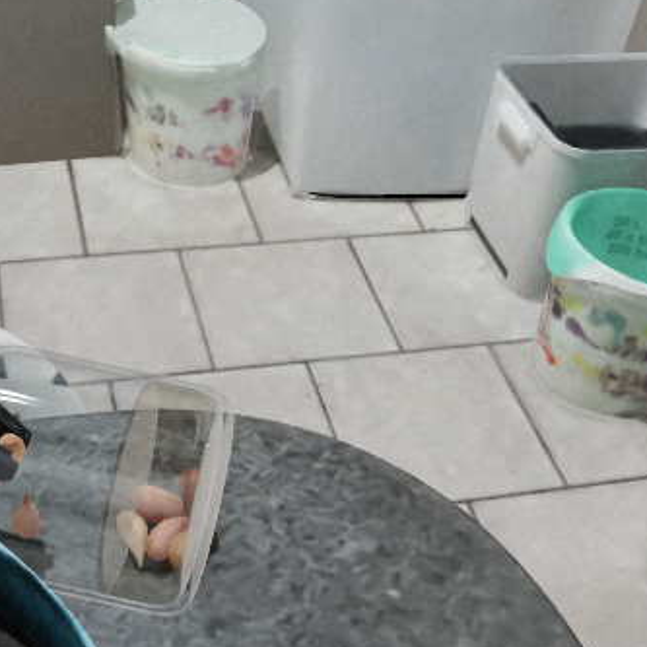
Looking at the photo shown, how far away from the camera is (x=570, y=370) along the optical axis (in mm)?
1727

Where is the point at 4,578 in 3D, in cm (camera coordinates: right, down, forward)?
(-11.2, 8.9, 37.8)

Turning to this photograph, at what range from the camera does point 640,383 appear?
1.70 meters

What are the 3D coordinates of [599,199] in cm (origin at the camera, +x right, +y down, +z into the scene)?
(43.3, -19.5, 175.1)

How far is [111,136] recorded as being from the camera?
209.9 centimetres

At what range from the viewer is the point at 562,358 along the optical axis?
1.73 metres

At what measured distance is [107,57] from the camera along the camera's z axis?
1.98 metres

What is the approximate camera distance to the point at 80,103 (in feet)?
6.65

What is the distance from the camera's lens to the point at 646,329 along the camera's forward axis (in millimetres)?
1628

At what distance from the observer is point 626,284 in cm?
158.6

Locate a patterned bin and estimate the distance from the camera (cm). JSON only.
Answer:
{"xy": [626, 362], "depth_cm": 167.5}
